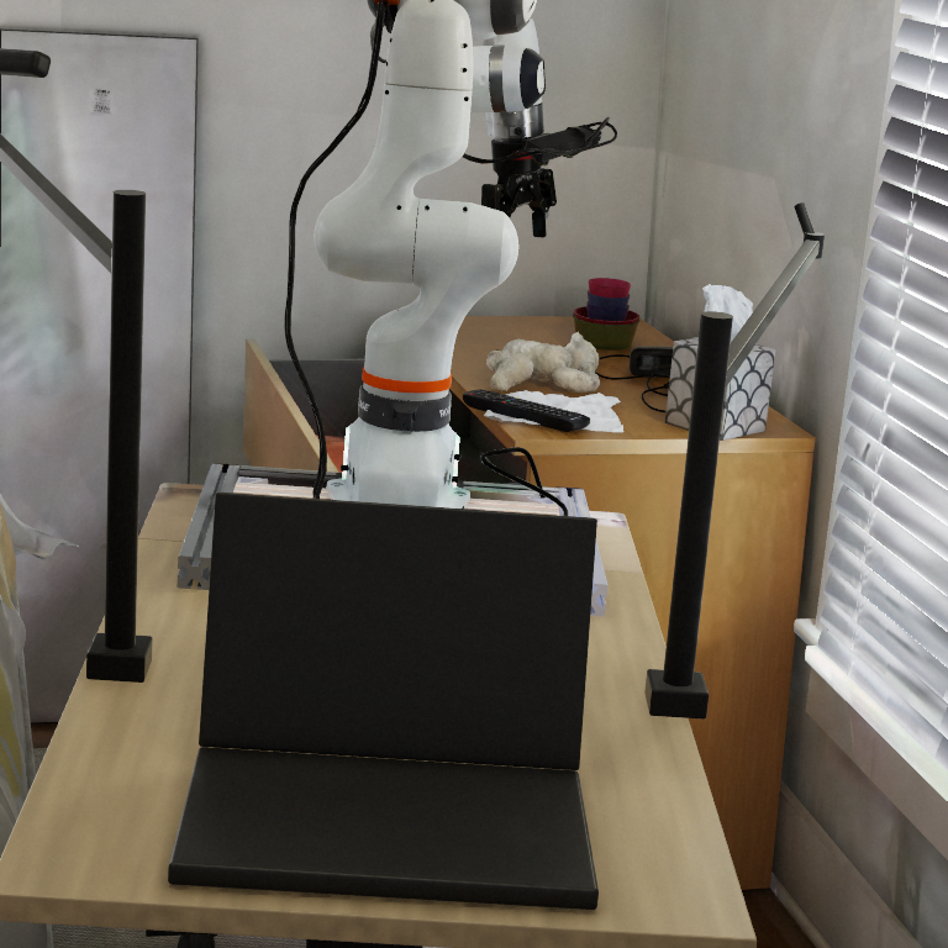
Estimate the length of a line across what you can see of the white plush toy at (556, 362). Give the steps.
Real size ~ 18.3 cm
Endpoints: (486, 362), (598, 362)
Size in pixels = 598 - 486 = 112 px
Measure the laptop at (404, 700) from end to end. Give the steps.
Real size ~ 36.0 cm
Endpoints: (202, 688), (583, 711)
Size in pixels = sqrt((583 - 202)**2 + (711 - 688)**2) = 382 px
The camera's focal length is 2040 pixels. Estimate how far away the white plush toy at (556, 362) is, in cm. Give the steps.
Depth = focal length * real size / size in pixels = 2040 * 18.3 / 112 = 333.3 cm
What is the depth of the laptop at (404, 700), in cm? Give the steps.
Depth = focal length * real size / size in pixels = 2040 * 36.0 / 382 = 192.3 cm
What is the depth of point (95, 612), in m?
3.746
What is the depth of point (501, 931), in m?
1.685
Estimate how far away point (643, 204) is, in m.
3.861
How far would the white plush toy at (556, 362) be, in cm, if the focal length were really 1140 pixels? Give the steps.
Depth = focal length * real size / size in pixels = 1140 * 18.3 / 112 = 186.3 cm
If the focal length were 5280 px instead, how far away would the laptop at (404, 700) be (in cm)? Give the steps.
Depth = focal length * real size / size in pixels = 5280 * 36.0 / 382 = 497.6 cm
